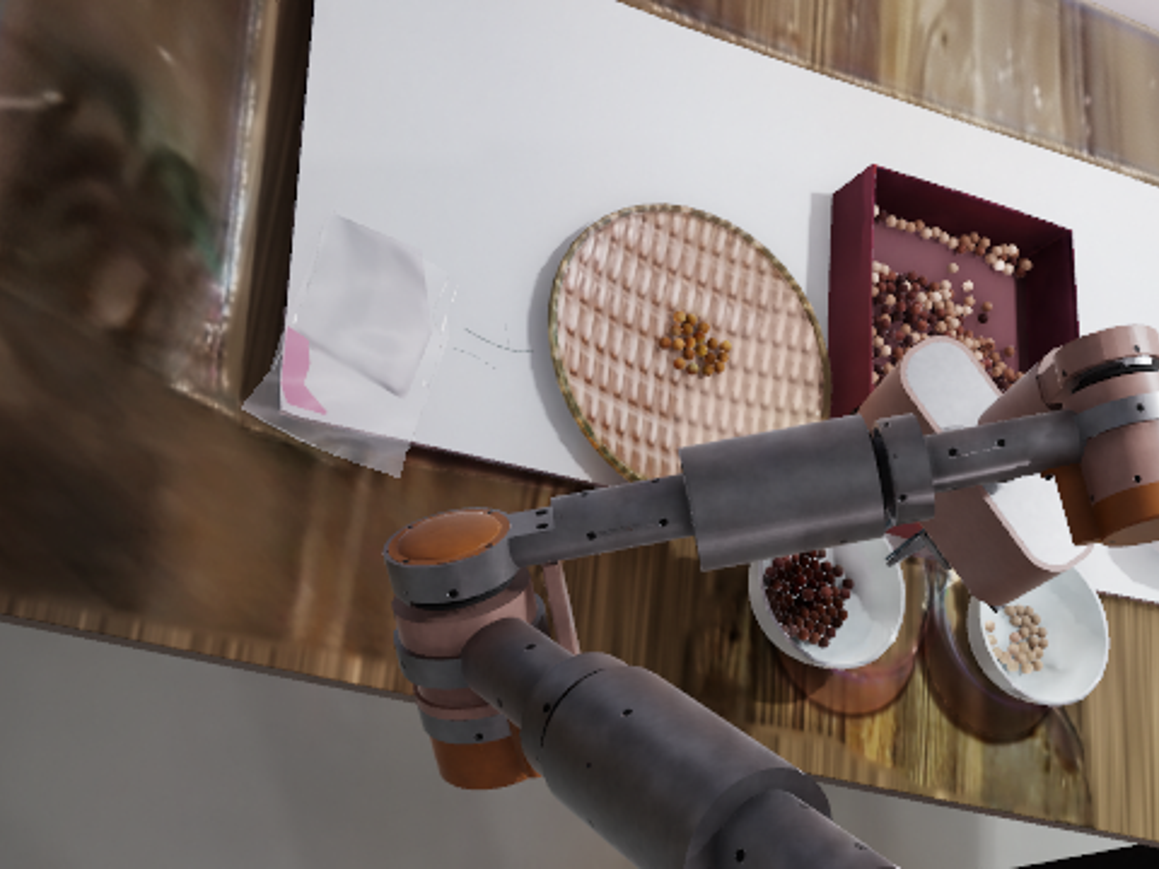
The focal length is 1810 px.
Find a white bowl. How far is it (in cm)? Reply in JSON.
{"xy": [1063, 595], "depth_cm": 128.2}
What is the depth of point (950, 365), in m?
1.004
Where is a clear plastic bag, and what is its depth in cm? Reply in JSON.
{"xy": [375, 358], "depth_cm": 107.6}
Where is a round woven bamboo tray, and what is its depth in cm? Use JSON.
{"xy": [607, 351], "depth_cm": 116.4}
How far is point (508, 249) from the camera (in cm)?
115.1
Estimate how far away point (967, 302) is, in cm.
133.3
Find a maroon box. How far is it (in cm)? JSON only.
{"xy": [1037, 329], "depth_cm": 135.9}
